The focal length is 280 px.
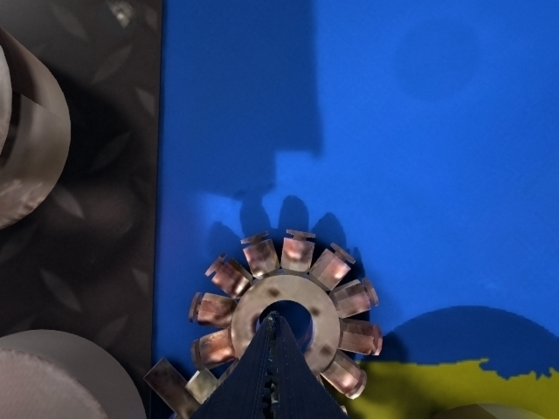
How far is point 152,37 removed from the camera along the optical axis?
14.9cm

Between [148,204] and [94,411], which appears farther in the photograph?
[148,204]

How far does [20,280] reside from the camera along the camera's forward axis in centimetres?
14.2

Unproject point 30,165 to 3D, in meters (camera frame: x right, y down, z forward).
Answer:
(-0.108, -0.019, 0.123)

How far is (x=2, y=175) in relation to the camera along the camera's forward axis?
112 mm

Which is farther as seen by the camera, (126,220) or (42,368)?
(126,220)

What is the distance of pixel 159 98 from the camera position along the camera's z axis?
0.484ft

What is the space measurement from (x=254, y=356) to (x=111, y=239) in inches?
4.43

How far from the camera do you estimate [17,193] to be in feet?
0.409

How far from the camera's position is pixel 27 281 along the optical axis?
5.58 inches

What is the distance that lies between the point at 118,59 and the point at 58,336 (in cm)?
14.1

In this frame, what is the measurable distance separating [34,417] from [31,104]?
0.125 m

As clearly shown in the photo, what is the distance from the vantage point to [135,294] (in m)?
0.142

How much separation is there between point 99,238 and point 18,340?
0.170 feet

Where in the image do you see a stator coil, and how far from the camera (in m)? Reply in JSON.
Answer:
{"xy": [263, 253], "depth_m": 0.129}

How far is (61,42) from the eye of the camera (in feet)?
0.488

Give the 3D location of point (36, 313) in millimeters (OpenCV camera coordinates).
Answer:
(-122, 52, 141)
